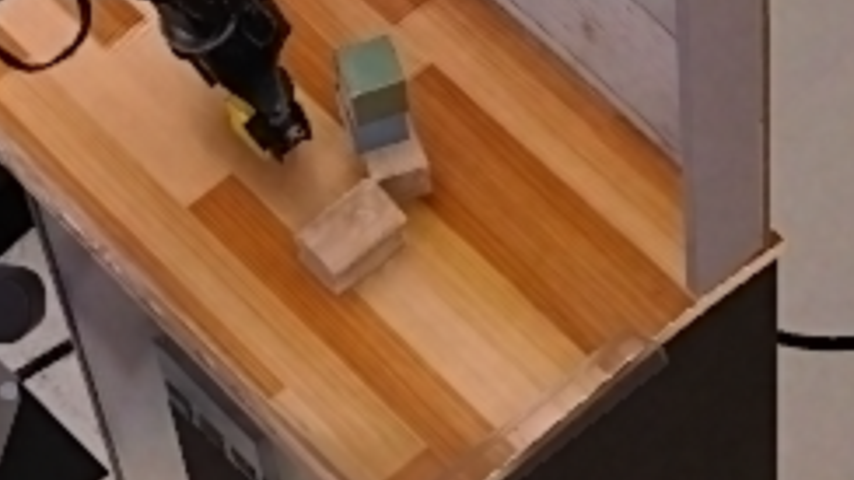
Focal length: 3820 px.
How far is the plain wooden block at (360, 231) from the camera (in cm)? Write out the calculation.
True span ≈ 5.5 cm
Endpoints: (311, 272), (395, 204)
Span in pixels = √((395 − 311)² + (272 − 204)²) = 108 px
Depth = focal length × true span ÷ span in pixels = 3820 × 5.5 ÷ 108 = 194.5 cm
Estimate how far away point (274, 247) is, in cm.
197.6
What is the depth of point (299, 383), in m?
1.93
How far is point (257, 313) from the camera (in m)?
1.96
